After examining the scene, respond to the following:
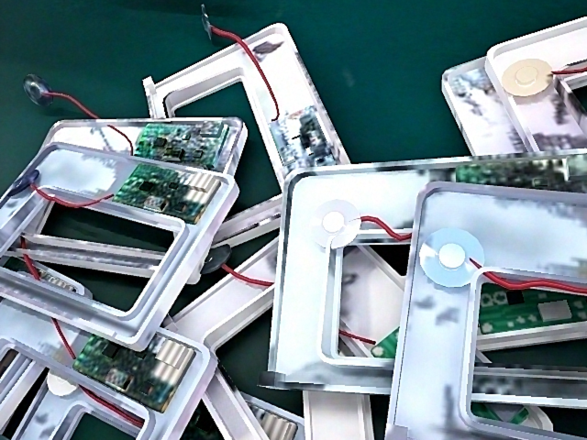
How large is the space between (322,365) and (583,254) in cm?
7.0

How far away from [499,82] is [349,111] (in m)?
0.053

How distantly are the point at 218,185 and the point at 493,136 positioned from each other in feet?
0.302

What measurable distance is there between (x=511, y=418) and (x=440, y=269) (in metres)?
0.037

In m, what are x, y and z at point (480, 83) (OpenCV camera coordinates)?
(0.065, -0.048, 0.189)

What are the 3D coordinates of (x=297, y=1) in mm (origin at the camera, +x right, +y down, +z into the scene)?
(2, -99, 243)

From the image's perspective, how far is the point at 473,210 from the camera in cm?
13.7

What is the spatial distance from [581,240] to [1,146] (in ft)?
0.799

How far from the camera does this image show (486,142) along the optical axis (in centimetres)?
17.3

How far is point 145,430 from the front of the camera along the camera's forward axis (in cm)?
14.2

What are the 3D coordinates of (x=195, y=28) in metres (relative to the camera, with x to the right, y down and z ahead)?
(-0.046, -0.090, 0.254)

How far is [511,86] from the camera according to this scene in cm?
17.1

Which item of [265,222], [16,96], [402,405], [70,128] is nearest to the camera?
[402,405]

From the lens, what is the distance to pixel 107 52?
265 millimetres

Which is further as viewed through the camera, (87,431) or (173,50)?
(173,50)

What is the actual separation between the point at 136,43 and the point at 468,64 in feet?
0.519

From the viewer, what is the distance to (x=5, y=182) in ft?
0.785

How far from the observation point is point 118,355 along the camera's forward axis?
160 millimetres

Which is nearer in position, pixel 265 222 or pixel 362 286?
pixel 362 286

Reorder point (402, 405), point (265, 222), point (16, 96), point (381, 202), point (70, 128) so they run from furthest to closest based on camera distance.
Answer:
point (16, 96), point (70, 128), point (265, 222), point (381, 202), point (402, 405)

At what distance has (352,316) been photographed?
0.508 feet

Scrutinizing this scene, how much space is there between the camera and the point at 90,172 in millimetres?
208

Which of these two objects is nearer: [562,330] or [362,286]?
[562,330]
